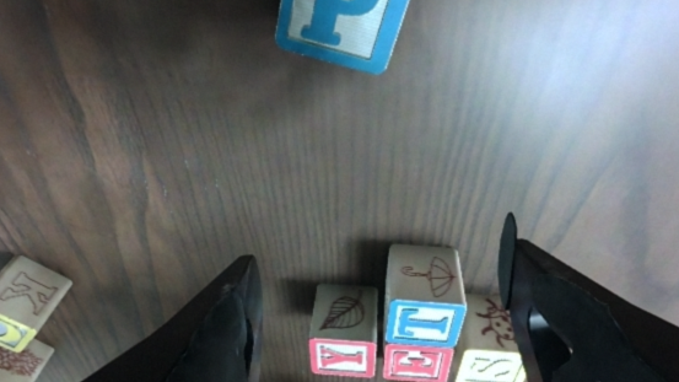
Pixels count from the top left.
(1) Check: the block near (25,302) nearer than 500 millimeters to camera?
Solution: yes
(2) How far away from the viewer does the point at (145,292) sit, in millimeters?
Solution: 239 millimeters, roughly.
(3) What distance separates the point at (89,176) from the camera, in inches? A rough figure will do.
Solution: 7 inches or so.
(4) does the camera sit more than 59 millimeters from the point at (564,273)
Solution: yes
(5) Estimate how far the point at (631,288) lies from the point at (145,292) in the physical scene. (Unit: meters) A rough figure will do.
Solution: ~0.24 meters
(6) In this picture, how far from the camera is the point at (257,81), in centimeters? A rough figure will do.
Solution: Its depth is about 15 centimeters.
